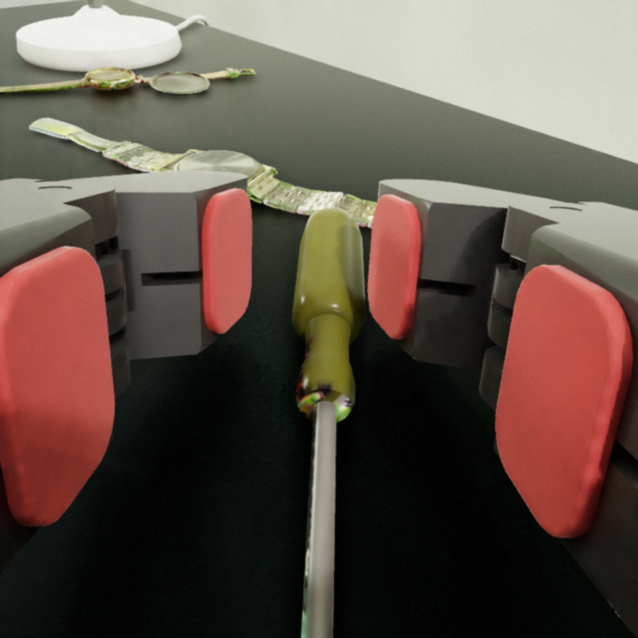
Query: Next: depth of the white lamp @ [80, 48] minus depth of the screwdriver @ [330, 328]. (Unit: inches) Return JSON.
Result: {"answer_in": 8.8}
Query: Say the depth of the watch back cover @ [163, 82]. (Unit: inches) Return JSON.
Result: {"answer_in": 14.4}
Query: How much distance separates the camera from the spot at [372, 168]? (Unit: inches) Return JSON.
Result: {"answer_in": 11.1}
Query: Along the viewing direction, how far away is the gold watch @ [109, 80]? (Unit: inches) Return JSON.
Result: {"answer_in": 13.7}
Query: Please compute the straight-line distance between the white lamp @ [80, 48] and the screwdriver @ [330, 328]. (Unit: inches) Return JSON.
Result: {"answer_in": 13.2}
